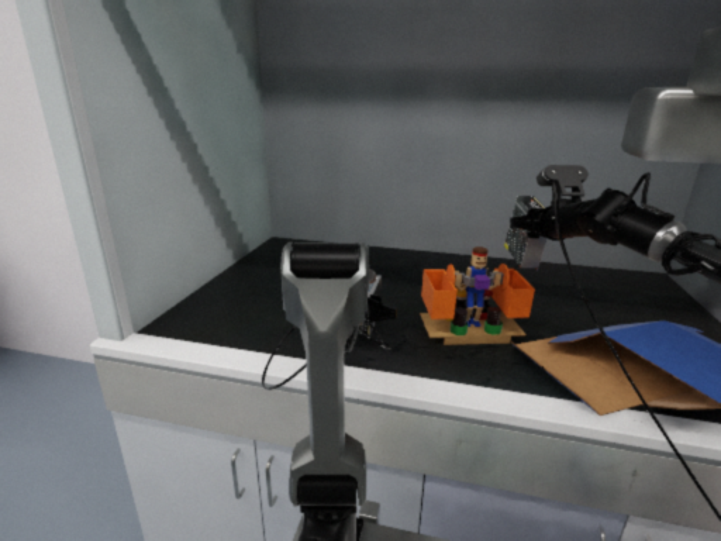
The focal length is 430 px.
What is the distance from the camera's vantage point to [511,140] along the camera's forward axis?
1314 mm

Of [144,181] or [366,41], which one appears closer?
[144,181]

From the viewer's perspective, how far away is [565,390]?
2.624ft

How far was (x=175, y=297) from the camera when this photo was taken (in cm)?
109.4

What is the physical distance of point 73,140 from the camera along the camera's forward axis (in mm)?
769

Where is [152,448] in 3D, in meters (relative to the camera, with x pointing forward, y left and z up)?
(1.009, 0.492, -0.422)

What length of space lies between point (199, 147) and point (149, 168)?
20.1cm

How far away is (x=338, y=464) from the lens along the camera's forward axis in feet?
1.70

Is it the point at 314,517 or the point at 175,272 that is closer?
the point at 314,517

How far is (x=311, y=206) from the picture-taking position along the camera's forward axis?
154.8 cm

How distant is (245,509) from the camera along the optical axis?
1011 millimetres

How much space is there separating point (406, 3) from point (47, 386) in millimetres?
2239

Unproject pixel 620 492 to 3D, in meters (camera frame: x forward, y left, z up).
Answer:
(0.744, -0.454, -0.387)

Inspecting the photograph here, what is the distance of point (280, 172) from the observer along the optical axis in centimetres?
152.8

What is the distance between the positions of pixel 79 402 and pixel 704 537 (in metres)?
2.22

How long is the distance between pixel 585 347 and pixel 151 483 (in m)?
1.08

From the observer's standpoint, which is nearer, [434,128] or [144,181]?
[144,181]

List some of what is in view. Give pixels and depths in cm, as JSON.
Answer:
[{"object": "orange toy", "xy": [513, 305], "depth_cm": 91.4}]
